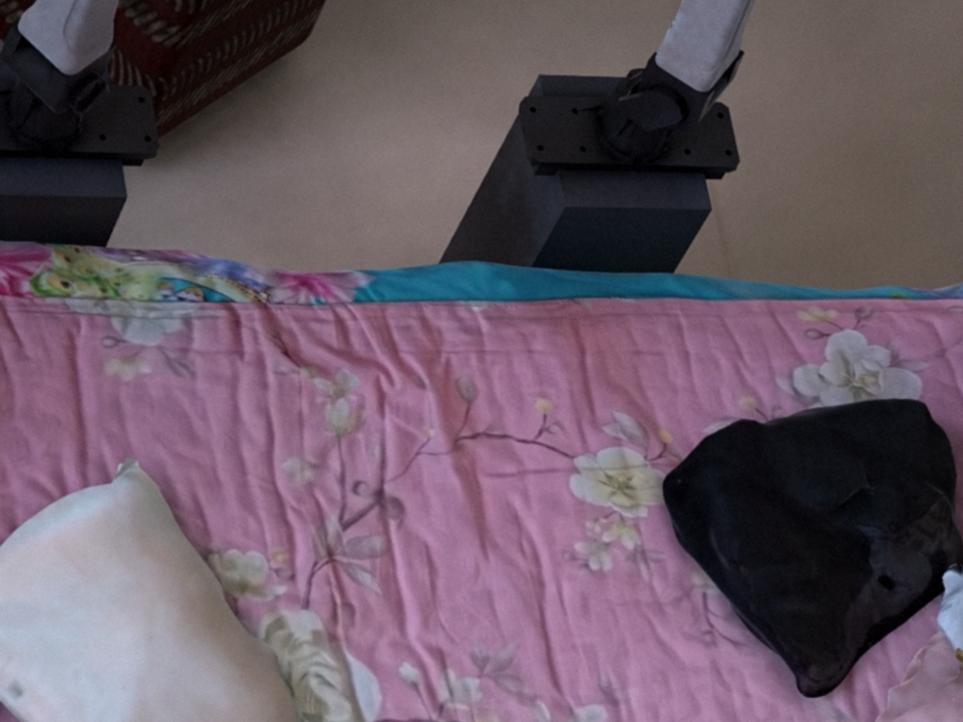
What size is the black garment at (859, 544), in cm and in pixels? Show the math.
Actual size ≈ 21.5 cm
Endpoints: (758, 421), (916, 613)
Apparent size = √((916 − 758)² + (613 − 421)²) = 249 px
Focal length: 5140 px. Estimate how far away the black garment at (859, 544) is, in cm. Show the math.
Distance = focal length × actual size ÷ apparent size = 5140 × 21.5 ÷ 249 = 443.8 cm
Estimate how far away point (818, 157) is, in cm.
532.2
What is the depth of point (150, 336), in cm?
434.5
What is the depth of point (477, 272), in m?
4.532
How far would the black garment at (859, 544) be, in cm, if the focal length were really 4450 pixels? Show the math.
Distance = focal length × actual size ÷ apparent size = 4450 × 21.5 ÷ 249 = 384.2 cm
